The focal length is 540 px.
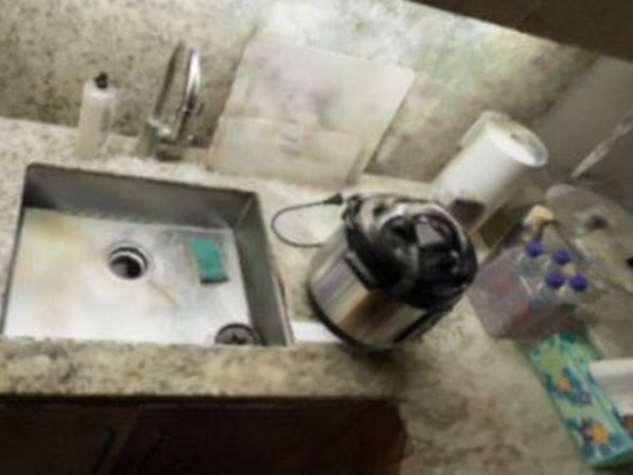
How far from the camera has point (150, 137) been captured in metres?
1.095

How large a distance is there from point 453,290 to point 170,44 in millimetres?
703

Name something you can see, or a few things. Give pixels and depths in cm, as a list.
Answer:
- cabinet door [52, 465]: 107.9 cm
- cutting board [322, 92]: 120.3 cm

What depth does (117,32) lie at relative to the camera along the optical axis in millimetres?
962

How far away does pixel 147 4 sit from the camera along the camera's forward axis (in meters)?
0.934

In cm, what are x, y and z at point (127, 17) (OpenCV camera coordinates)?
(-36.7, -42.8, 94.3)

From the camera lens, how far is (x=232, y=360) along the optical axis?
0.956 meters

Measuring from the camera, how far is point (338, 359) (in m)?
1.069

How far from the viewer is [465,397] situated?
45.60 inches

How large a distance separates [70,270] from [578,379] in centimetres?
103.2

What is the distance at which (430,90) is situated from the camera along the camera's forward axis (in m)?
1.317

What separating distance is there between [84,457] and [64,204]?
52.3cm

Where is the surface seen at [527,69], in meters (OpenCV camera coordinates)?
(0.479, -0.409, 1.344)

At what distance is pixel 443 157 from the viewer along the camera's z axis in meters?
1.529
